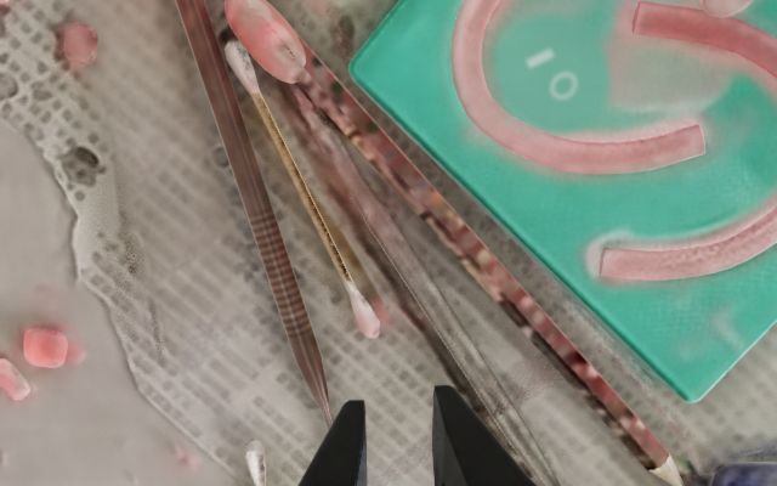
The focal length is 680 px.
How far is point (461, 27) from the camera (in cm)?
13.3
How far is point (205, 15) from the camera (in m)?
0.147
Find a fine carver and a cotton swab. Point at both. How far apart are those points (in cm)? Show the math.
Fine carver: at (290, 299), depth: about 15.5 cm
Cotton swab: at (234, 54), depth: about 14.8 cm
Gap across the image: about 5.5 cm
Depth gap = 15.5 - 14.8 = 0.7 cm
Straight-line distance = sqrt(gap across the image^2 + depth gap^2) = sqrt(5.5^2 + 0.7^2) = 5.5 cm
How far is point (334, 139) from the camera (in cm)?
15.3
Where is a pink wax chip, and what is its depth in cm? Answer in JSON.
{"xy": [55, 350], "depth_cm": 16.0}
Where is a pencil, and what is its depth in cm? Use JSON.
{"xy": [459, 238], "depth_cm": 15.2}
